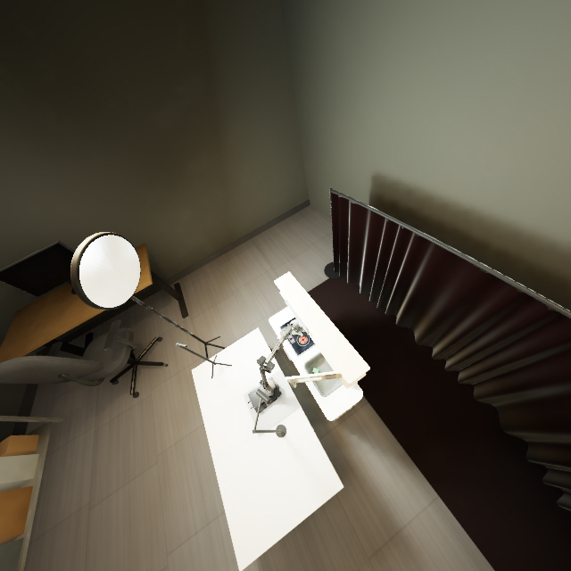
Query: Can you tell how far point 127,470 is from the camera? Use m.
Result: About 1.73 m.
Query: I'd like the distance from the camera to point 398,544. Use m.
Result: About 1.19 m.
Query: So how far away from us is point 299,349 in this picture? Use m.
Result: About 1.42 m.
